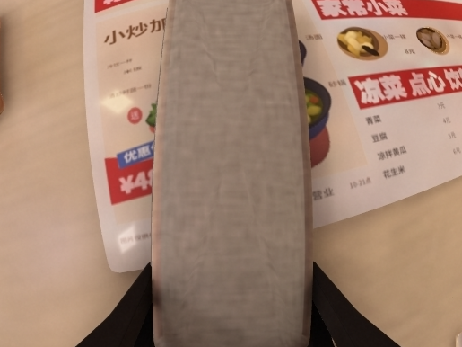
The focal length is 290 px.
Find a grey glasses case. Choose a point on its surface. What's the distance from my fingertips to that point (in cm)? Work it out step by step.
Where the fingertips would meet: at (231, 272), depth ≈ 11.0 cm
Grey glasses case: at (217, 93), depth ≈ 10.6 cm
Forward = object depth − fingertip depth = 10.6 − 11.0 = -0.4 cm
Right of the fingertips ≈ -0.6 cm
Down from the fingertips ≈ -7.0 cm
Total distance = √(forward² + right² + down²) = √((-0.4)² + (-0.6)² + (-7.0)²) = 7.0 cm
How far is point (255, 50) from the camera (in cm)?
11.0
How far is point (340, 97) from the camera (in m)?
0.14
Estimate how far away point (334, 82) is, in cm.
14.3
